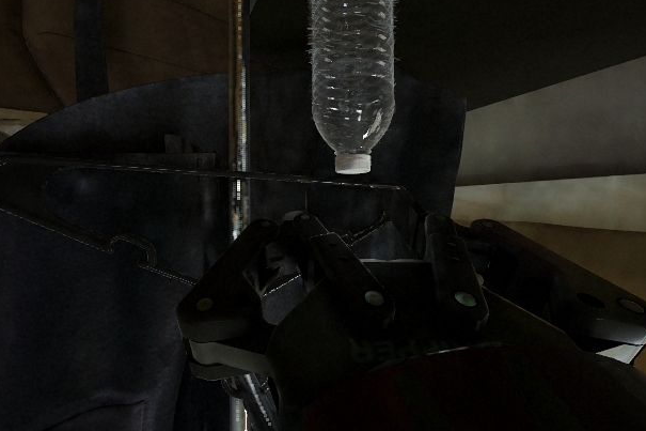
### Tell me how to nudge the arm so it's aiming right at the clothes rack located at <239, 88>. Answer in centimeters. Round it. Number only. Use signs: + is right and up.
-10, +6

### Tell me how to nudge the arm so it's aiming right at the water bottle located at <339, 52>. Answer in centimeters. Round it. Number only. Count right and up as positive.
-1, +9

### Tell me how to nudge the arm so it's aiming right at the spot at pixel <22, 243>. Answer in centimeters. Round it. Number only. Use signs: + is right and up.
-29, -6

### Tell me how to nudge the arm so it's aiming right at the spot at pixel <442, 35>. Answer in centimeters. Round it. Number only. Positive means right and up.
+15, +13

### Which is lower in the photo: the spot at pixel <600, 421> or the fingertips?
the spot at pixel <600, 421>

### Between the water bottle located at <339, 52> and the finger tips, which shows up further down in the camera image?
the finger tips

